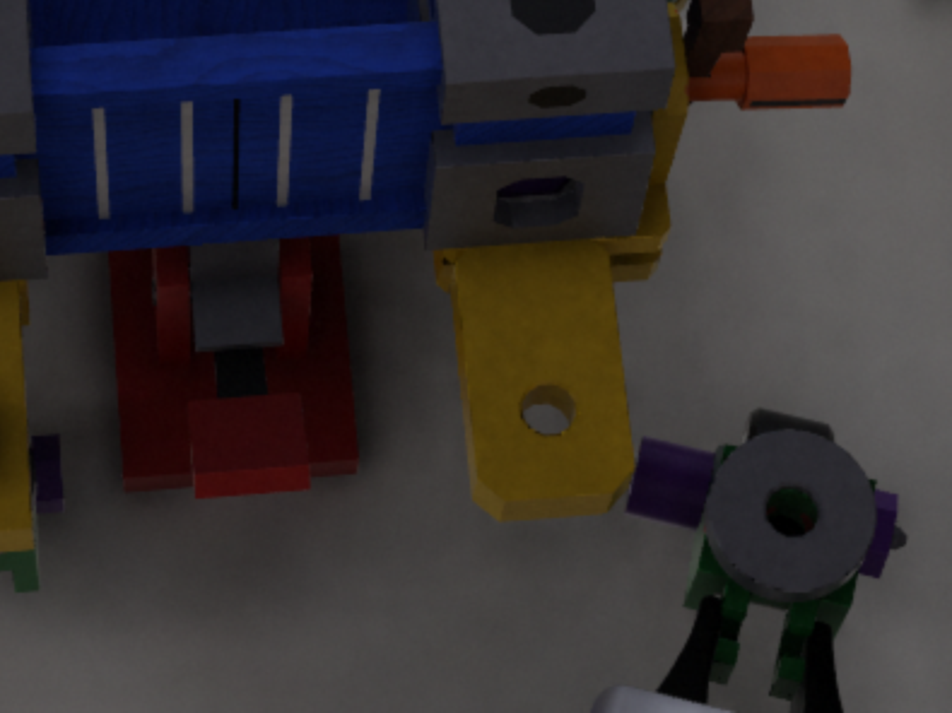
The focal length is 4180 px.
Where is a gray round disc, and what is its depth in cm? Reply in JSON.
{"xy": [806, 567], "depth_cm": 115.0}
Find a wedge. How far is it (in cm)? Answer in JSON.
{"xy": [721, 22], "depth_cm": 112.4}
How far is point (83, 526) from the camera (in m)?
1.24
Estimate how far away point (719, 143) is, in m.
1.32
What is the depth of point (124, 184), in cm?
113.3
